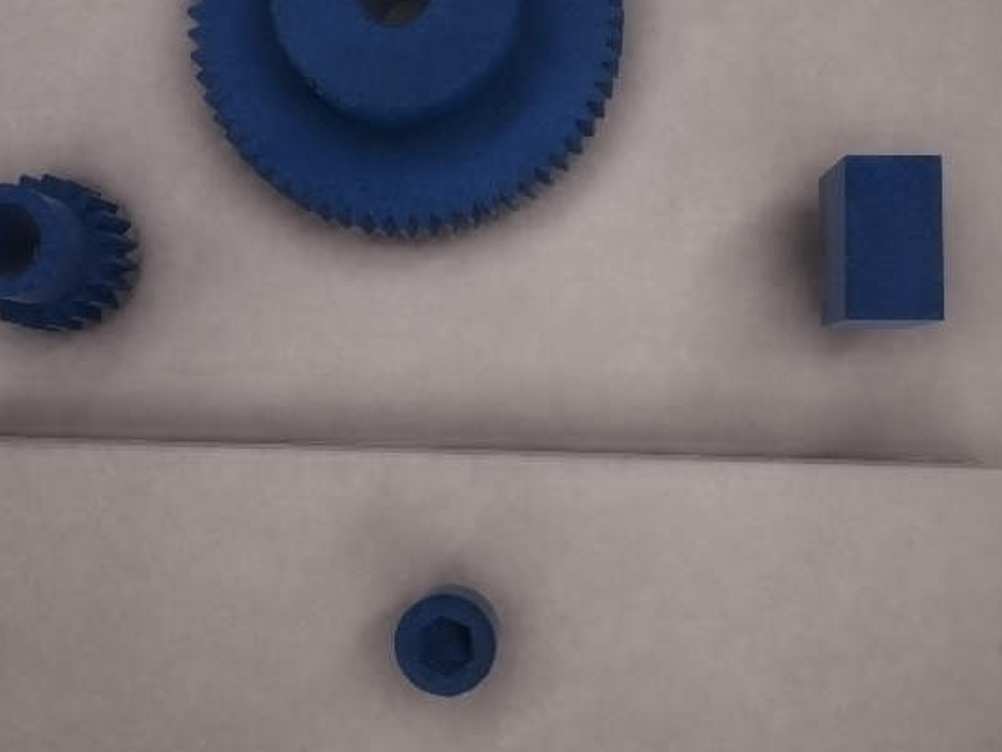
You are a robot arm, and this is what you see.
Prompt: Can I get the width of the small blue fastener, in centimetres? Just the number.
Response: 1.4

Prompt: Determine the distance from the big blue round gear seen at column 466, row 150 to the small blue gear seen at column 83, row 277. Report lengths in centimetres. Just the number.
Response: 5.7

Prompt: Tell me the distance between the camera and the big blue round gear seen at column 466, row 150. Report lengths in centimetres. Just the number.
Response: 17.5

